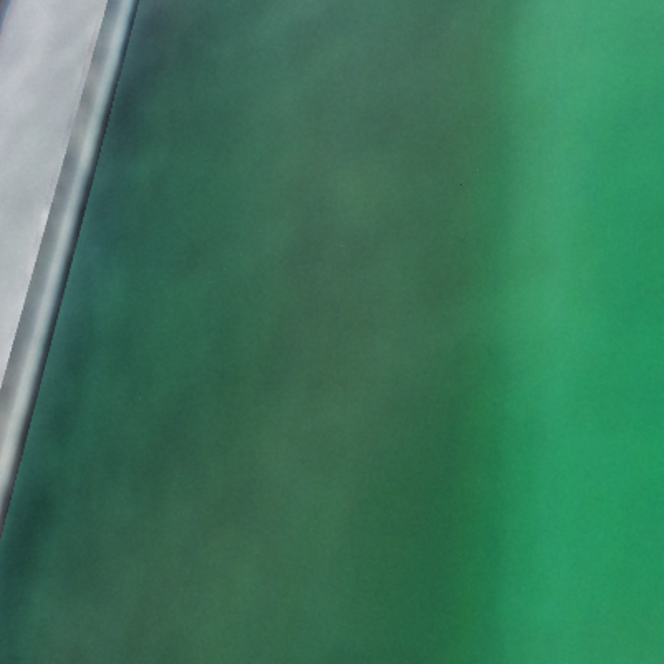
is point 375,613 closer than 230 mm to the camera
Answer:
No.
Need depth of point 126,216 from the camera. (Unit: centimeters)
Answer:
70.0
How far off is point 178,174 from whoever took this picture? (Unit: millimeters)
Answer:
700
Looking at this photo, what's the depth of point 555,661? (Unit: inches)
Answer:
17.3
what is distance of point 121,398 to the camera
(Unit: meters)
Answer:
0.619
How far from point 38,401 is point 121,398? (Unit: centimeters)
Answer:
4.8
